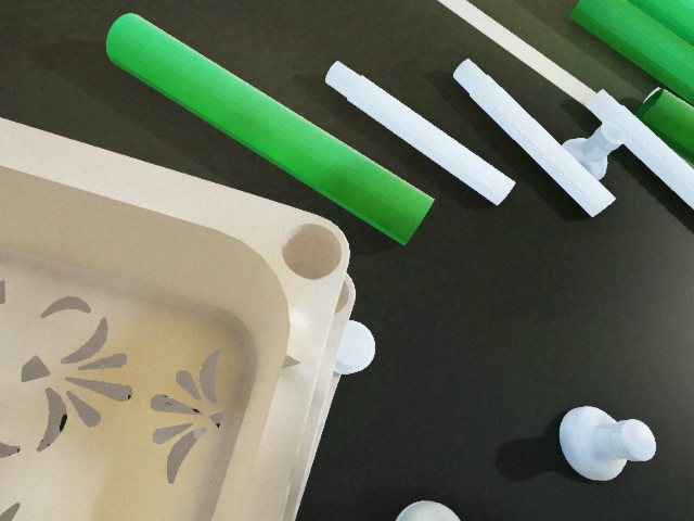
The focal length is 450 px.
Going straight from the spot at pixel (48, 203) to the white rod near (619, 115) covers three hundred fifty-four millimetres.
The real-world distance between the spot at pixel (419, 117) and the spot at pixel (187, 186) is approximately two hundred one millimetres.
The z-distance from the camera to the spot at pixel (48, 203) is one hundred eleven millimetres.
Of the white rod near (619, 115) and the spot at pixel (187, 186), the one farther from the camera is the white rod near (619, 115).
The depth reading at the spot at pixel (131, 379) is one hundred thirty-two millimetres.
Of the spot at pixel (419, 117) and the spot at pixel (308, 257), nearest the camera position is the spot at pixel (308, 257).
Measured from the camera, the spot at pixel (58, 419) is one hundred fifty-five millimetres away.
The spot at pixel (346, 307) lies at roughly one hundred forty-four millimetres from the camera.
